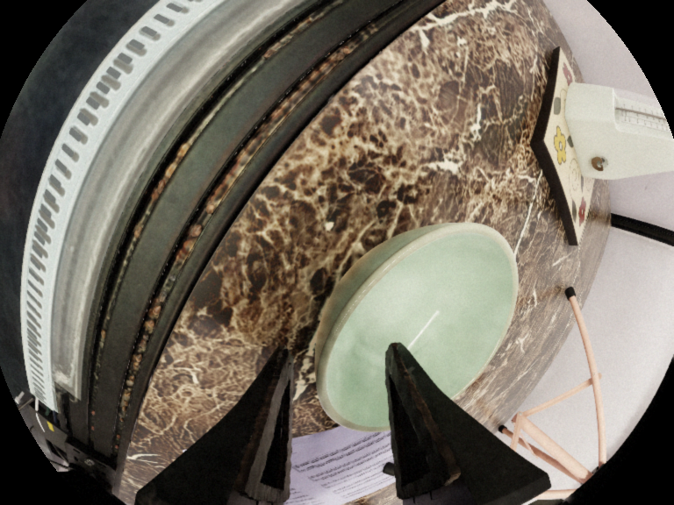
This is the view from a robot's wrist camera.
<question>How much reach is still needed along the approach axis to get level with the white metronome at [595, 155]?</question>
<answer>128 millimeters.</answer>
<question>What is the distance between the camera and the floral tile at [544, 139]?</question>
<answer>151 millimeters.</answer>
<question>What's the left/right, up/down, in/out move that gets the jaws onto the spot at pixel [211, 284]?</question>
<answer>Left 69 millimeters, then up 10 millimeters, then forward 31 millimeters.</answer>
